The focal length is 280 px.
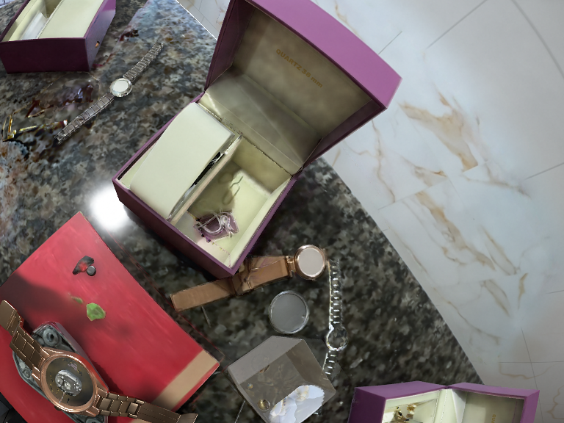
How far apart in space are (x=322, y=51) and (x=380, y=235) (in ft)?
0.79

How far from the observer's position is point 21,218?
6.67 inches

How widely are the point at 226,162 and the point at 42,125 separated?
0.19 metres

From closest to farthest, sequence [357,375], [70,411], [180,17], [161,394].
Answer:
1. [70,411]
2. [161,394]
3. [357,375]
4. [180,17]

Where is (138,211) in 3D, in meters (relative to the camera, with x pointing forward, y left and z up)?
(0.200, 0.111, 0.000)

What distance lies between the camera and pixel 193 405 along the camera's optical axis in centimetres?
19.1

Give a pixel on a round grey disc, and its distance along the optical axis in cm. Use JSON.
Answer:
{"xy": [283, 308], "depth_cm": 24.7}

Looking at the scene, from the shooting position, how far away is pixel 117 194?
0.643 feet

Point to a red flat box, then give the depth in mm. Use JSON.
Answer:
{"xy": [140, 355], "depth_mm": 170}

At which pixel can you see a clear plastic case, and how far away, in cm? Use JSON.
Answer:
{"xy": [277, 375], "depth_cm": 22.6}

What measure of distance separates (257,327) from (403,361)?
194 millimetres

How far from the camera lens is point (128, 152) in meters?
0.23

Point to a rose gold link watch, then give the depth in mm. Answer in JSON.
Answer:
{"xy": [84, 398], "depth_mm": 122}

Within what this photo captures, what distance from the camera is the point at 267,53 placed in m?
0.19

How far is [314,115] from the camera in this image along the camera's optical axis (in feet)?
0.74

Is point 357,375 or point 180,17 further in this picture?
point 180,17

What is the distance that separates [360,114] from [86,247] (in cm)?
21.6

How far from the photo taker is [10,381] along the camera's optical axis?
0.11m

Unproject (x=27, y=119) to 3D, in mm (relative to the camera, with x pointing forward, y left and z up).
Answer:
(187, 248, 90)

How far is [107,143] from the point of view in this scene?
220mm

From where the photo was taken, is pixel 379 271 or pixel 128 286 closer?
pixel 128 286
